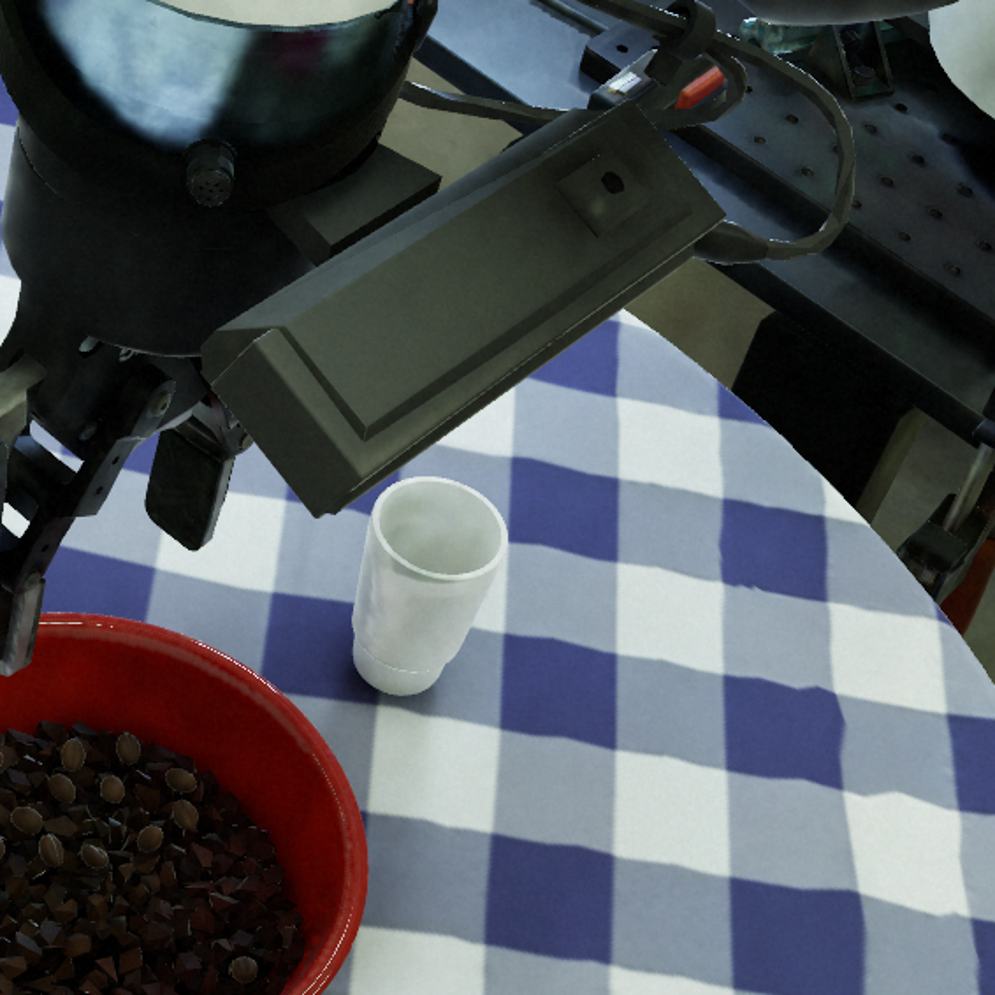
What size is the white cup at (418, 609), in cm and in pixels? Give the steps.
Real span ≈ 7.6 cm
Endpoints: (398, 694), (451, 480)
Span in pixels = √((451 − 398)² + (694 − 480)²) = 220 px
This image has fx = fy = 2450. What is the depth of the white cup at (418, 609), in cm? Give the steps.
Distance from the camera = focal length × real span / span in pixels = 2450 × 7.6 / 220 = 84.6 cm
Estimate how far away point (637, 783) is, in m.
0.82
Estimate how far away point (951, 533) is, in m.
0.98
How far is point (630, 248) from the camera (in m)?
0.54
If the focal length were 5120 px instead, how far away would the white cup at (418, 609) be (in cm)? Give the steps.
Distance from the camera = focal length × real span / span in pixels = 5120 × 7.6 / 220 = 176.9 cm
